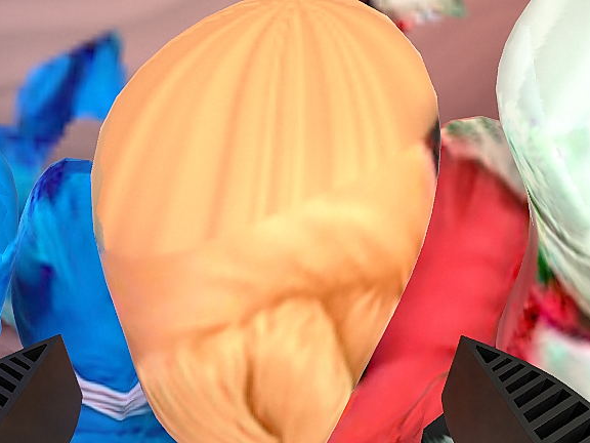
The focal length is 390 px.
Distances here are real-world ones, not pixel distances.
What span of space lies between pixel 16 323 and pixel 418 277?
0.144 meters

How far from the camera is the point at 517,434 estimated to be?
7.7 cm

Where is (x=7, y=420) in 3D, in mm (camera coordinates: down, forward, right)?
(38, 70, -55)

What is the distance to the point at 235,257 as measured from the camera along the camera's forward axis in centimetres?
8.5

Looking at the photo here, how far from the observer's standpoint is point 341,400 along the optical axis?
11.2 cm

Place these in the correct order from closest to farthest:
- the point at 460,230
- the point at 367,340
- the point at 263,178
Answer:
the point at 263,178 → the point at 367,340 → the point at 460,230

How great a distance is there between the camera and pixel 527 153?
0.330 feet

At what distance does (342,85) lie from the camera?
84mm

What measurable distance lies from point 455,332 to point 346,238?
2.61 inches

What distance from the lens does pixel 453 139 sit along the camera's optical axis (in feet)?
0.412

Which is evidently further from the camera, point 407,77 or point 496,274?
point 496,274

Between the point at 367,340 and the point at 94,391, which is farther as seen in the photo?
the point at 94,391

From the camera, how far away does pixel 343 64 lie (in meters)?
0.084

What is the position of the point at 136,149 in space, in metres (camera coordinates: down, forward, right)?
(-0.015, 0.080, -0.034)

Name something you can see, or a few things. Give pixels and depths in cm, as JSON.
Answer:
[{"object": "light orange yarn skein", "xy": [321, 177], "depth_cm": 8.5}]

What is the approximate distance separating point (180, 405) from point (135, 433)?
0.224ft

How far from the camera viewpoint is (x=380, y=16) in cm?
9.3

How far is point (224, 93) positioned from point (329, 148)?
0.082ft
